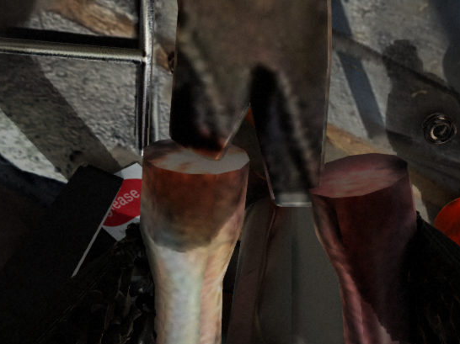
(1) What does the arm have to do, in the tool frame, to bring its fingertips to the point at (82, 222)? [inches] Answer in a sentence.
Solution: In gripper coordinates, the offset from the fingertips to the point at (82, 222) is 6.5 inches to the left, 7.6 inches down and 8.9 inches forward.
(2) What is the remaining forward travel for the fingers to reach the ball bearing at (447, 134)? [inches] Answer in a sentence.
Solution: Projected onto the approach axis, the distance from the fingertips to the ball bearing at (447, 134) comes to 11.3 inches.
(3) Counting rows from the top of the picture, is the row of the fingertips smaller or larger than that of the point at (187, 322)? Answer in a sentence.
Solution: The row number is smaller for the fingertips.
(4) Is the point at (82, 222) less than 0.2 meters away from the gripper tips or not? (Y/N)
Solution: N.
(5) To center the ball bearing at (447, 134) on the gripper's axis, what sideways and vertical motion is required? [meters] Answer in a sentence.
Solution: In the end effector's frame, pointing the fingers straight at the ball bearing at (447, 134) calls for a shift of 0.148 meters to the right and 0.148 meters down.
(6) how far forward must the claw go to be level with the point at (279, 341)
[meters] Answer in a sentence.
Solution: Moving straight along its axis, the tool tip reaches the level of the point at (279, 341) after 0.125 meters.
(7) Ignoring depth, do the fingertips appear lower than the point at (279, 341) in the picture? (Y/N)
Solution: N.
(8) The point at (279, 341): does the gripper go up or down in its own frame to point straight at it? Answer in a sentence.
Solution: In the gripper's frame, pointing straight at the point at (279, 341) requires the gripper to move down.
